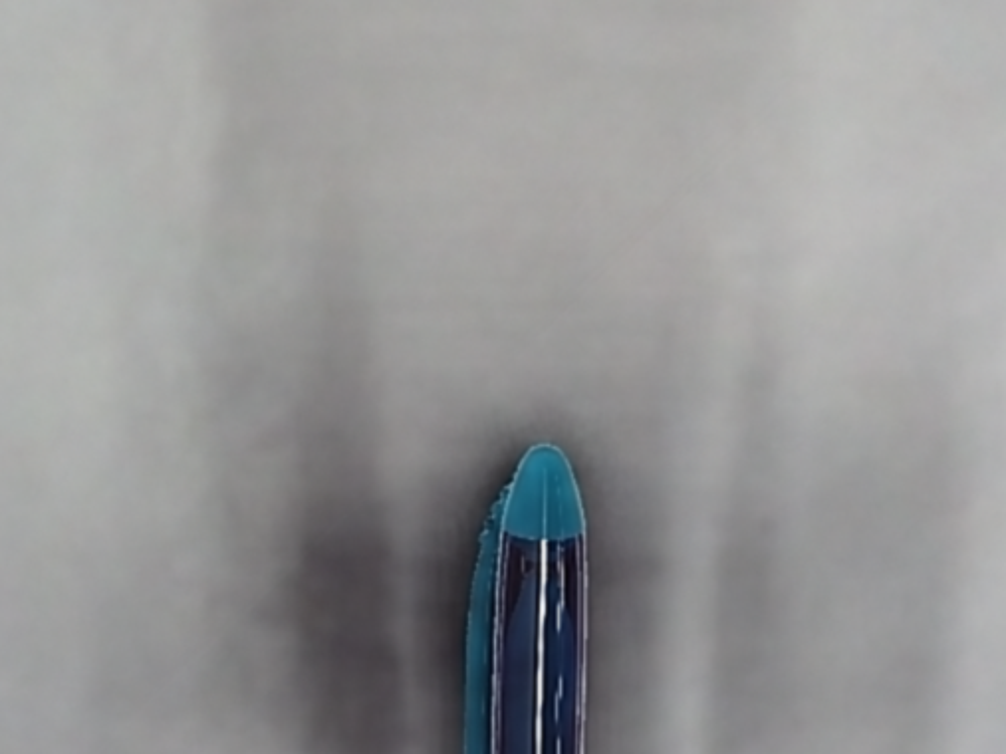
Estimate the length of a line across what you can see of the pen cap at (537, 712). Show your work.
True size: about 1.6 cm
Edges: (466, 711), (583, 714)
Apparent size = sqrt((583 - 466)^2 + (714 - 711)^2) = 117 px
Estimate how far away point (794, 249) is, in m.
0.095
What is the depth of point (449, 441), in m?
0.096
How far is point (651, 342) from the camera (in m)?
0.095
